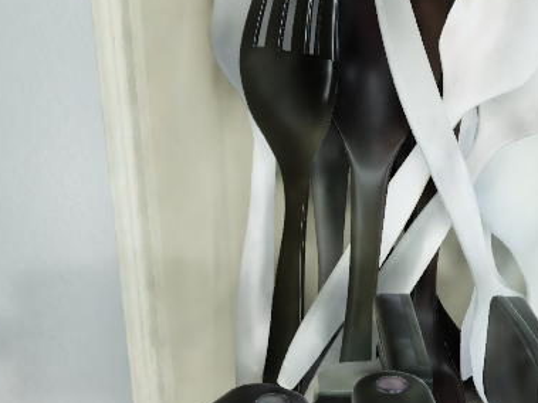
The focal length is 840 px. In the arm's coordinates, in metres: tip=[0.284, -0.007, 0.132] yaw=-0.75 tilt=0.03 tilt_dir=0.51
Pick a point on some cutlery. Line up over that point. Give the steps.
Cutlery: at (308, 83)
Where the gripper would land: (406, 243)
Offset right in the picture ≈ -0.028 m
Offset up in the picture ≈ 0.045 m
Picture right, in the arm's axes = (cos(yaw), sin(yaw)) = (cos(-0.75), sin(-0.75)) = (0.732, -0.682)
Picture up, in the arm's axes = (-sin(yaw), cos(yaw)) = (0.682, 0.732)
Move = offset right · picture right + offset up · picture up = -0.028 · (0.732, -0.682) + 0.045 · (0.682, 0.732) = (0.010, 0.052) m
Goal = tip + move = (0.284, -0.007) + (0.010, 0.052) = (0.294, 0.045) m
Length of the move = √(0.010² + 0.052²) = 0.053 m
Lined up before moving (within 0.02 m)? 0.053 ≥ 0.02, so no
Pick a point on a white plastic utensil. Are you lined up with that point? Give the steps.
White plastic utensil: at (409, 78)
Where the gripper would land: (406, 243)
Offset right in the picture ≈ -0.003 m
Offset up in the picture ≈ 0.045 m
Picture right, in the arm's axes = (cos(yaw), sin(yaw)) = (cos(-0.75), sin(-0.75)) = (0.732, -0.682)
Picture up, in the arm's axes = (-sin(yaw), cos(yaw)) = (0.682, 0.732)
Move = offset right · picture right + offset up · picture up = -0.003 · (0.732, -0.682) + 0.045 · (0.682, 0.732) = (0.028, 0.035) m
Goal = tip + move = (0.284, -0.007) + (0.028, 0.035) = (0.312, 0.028) m
Length of the move = √(0.028² + 0.035²) = 0.045 m
Lined up (within 0.02 m)? 0.045 ≥ 0.02, so no
